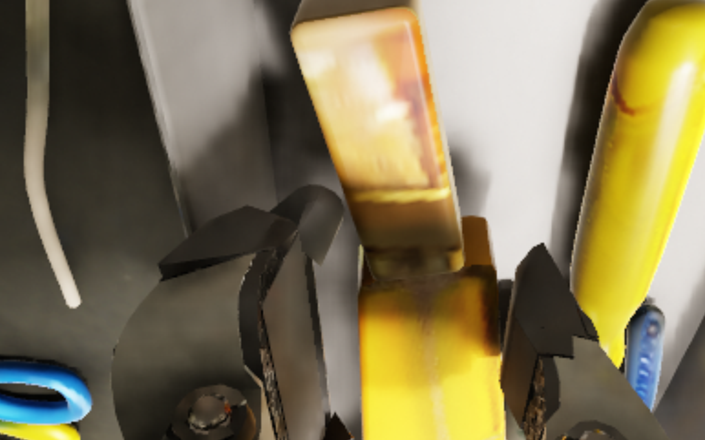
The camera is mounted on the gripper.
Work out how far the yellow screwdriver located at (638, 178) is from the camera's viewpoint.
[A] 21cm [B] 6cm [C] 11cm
C
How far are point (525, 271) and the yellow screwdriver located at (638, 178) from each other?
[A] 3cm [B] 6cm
A
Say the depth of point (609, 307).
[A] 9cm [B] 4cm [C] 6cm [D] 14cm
D
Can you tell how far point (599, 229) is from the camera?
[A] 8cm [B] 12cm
B
